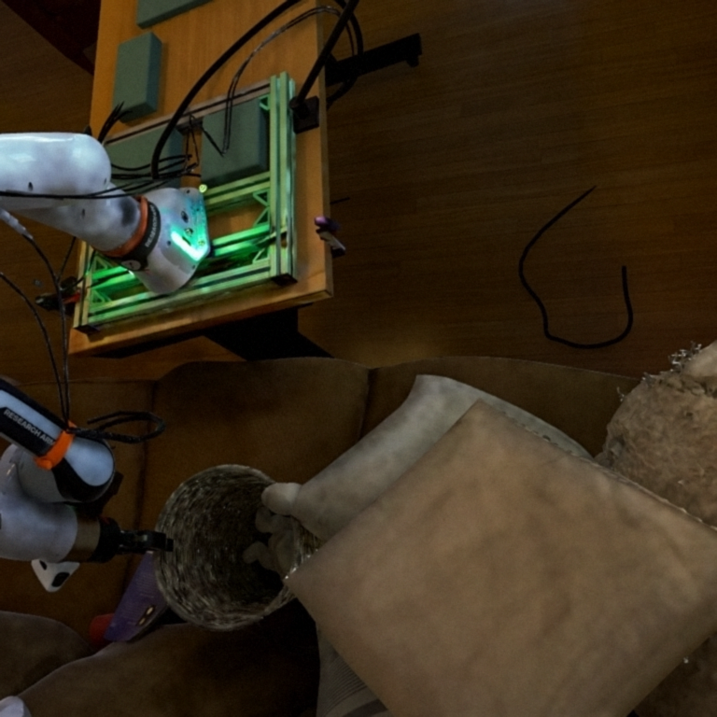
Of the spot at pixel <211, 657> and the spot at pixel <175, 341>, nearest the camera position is the spot at pixel <211, 657>.
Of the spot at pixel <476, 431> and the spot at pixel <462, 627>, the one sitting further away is the spot at pixel <476, 431>.
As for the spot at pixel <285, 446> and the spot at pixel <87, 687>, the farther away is the spot at pixel <285, 446>.
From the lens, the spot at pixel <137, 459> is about 1.79 meters away.
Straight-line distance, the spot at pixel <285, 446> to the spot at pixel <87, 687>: 0.58 meters.
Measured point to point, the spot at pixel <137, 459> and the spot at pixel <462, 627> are 1.12 meters apart.
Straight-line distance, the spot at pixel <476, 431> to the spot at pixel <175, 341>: 0.75 meters.
